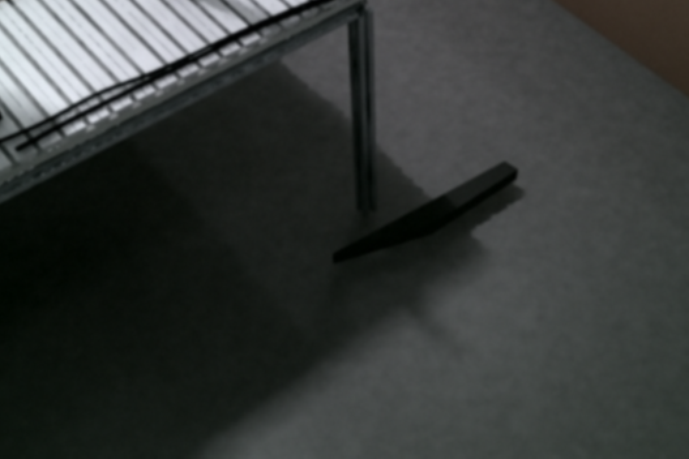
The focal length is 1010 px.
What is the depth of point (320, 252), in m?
2.473
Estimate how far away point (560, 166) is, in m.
2.711
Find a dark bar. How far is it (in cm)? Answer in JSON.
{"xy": [390, 236], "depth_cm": 242.0}
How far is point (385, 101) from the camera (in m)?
2.833
